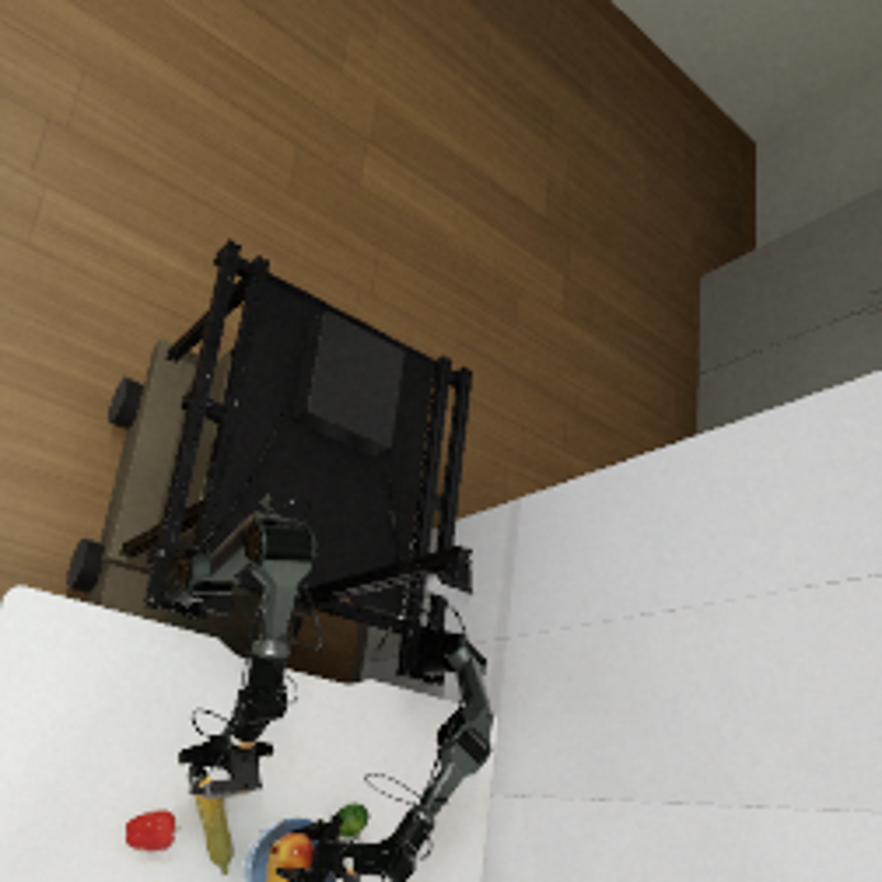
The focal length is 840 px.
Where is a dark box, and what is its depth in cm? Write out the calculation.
Location: (348, 407)
Opposite edges: (339, 440), (360, 329)
Span in the image = sqrt((360 - 339)**2 + (440 - 329)**2) = 113 px
Actual span ~ 27.3 cm
Distance = focal length * actual span / span in the image = 840 * 27.3 / 113 = 202.9 cm
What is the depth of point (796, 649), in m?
1.547
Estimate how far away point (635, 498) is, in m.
1.982
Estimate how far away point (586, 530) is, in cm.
208.4
